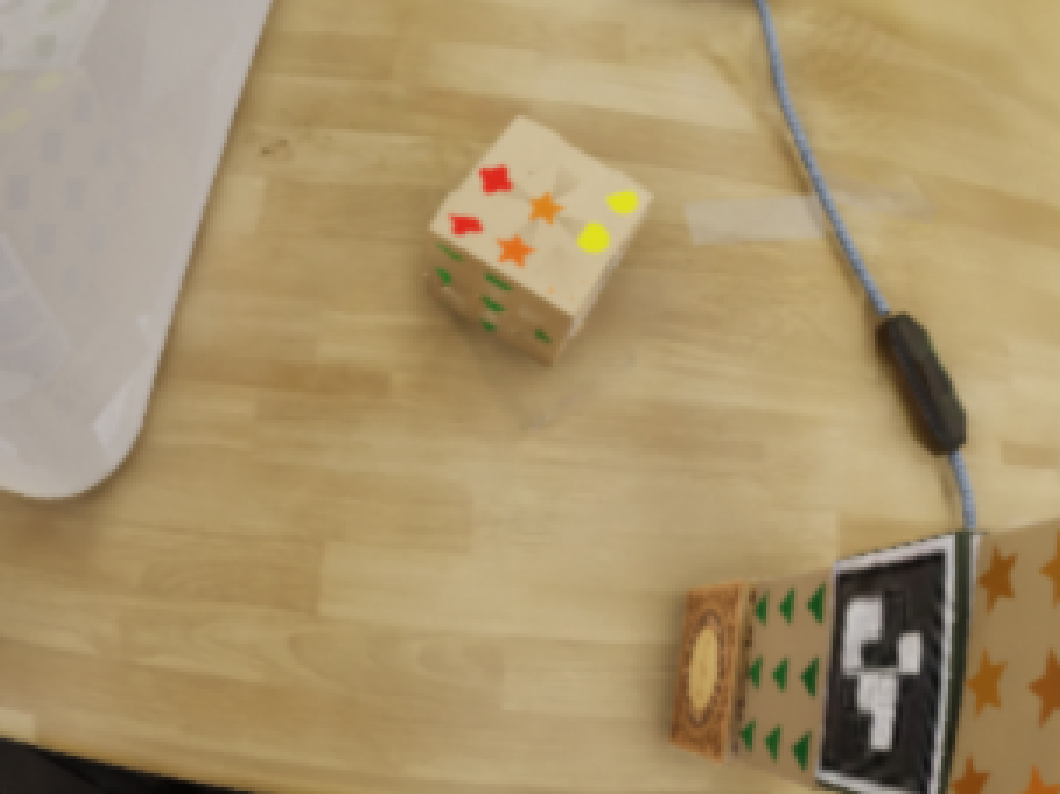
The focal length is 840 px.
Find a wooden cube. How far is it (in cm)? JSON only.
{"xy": [512, 274], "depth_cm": 26.6}
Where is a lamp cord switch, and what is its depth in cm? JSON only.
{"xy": [921, 407], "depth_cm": 30.6}
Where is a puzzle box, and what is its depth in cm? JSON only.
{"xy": [708, 627], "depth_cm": 26.4}
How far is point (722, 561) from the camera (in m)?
0.301
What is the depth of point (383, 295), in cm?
32.1
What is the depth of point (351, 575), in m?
0.291
